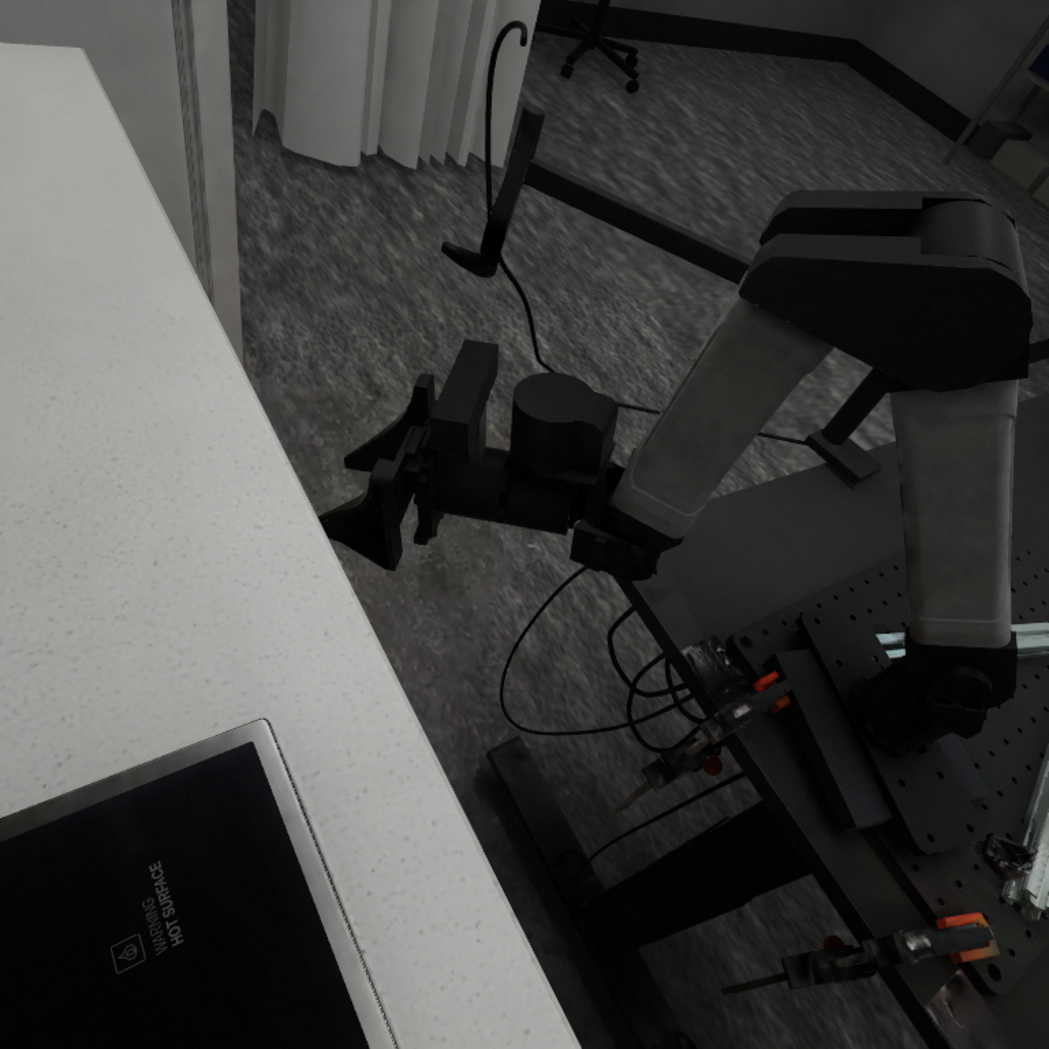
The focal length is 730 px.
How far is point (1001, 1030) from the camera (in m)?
0.498
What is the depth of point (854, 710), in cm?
57.2
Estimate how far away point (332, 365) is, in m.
1.784
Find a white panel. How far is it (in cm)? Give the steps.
Pixel: (215, 231)
Edge pixels: (188, 185), (234, 181)
Apparent size = √((234 - 188)² + (185 - 181)²) = 46 px
Actual size ≈ 5.5 cm
Depth = focal length · actual size / apparent size = 730 · 5.5 / 46 = 87.3 cm
